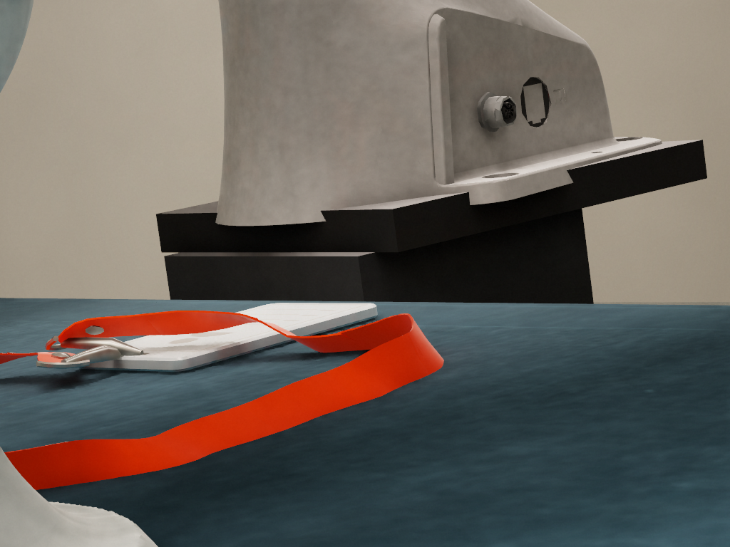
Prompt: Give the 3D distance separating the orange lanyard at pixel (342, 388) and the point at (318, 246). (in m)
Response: 0.400

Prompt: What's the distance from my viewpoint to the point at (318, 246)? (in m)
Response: 1.084

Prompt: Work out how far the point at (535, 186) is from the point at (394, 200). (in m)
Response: 0.066

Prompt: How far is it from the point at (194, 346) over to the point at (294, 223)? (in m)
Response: 0.298

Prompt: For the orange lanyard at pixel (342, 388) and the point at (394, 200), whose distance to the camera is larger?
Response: point at (394, 200)

